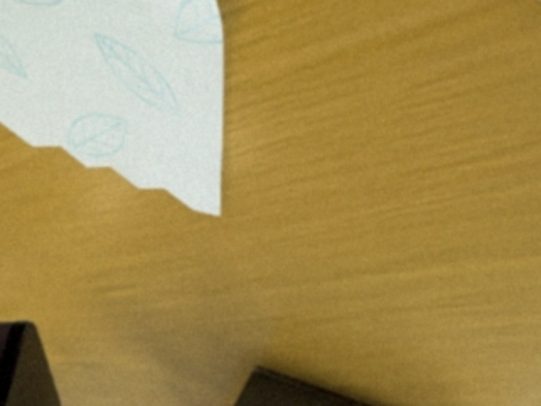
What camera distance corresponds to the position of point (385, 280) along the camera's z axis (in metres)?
0.369

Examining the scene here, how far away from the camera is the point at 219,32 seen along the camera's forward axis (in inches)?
12.06

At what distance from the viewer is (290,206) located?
0.361 metres

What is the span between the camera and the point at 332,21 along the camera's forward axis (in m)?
0.286

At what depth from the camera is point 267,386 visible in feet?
1.478

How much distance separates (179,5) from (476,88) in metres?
0.100

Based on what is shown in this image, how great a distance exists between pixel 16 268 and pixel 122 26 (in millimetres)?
213

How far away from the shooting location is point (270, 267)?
39.6cm

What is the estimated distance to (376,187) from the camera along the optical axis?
332 millimetres

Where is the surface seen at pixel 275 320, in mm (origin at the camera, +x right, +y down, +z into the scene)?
(3, 54, 425)

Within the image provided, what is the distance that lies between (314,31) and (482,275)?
0.379ft

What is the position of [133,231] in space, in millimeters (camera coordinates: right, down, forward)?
(-61, 13, 422)

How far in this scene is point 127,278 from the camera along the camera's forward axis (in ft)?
1.493

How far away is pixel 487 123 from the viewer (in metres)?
0.288

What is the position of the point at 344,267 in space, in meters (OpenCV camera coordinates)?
(0.030, 0.026, 0.374)
